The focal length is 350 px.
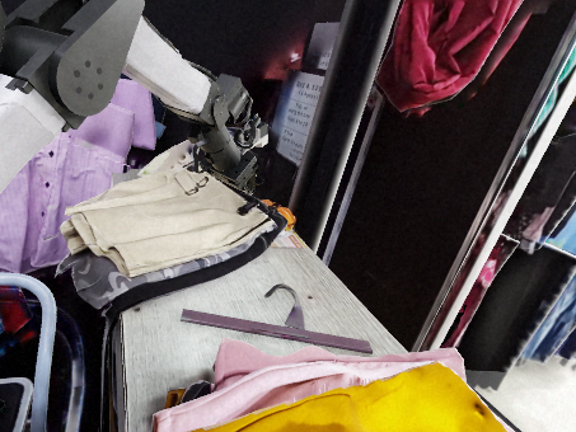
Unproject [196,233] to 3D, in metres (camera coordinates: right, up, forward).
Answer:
(-0.189, -0.034, 0.694)

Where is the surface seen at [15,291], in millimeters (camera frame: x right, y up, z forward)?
(-783, -217, 935)

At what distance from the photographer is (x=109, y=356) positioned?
100.6cm

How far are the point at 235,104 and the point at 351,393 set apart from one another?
18.42 inches

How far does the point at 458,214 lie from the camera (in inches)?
52.77

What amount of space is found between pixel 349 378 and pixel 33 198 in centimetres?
91.3

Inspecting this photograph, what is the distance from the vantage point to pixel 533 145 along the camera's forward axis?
1244 millimetres

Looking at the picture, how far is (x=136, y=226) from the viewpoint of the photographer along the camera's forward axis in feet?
2.106

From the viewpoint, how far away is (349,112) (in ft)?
2.641

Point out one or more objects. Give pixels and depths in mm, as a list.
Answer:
- pale pink garment (169, 419): 350 mm
- black garment (117, 303): 497 mm
- dark purple hanger (197, 317): 519 mm

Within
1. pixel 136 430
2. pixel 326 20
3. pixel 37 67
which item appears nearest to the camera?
pixel 37 67

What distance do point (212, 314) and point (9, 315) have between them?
0.814 meters

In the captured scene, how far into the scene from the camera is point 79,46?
0.263 meters

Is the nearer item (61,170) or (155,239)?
(155,239)

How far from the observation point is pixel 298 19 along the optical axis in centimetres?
124.3

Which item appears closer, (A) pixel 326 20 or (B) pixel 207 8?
(A) pixel 326 20

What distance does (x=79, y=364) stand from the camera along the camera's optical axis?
58.32 inches

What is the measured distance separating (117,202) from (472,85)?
124.4 centimetres
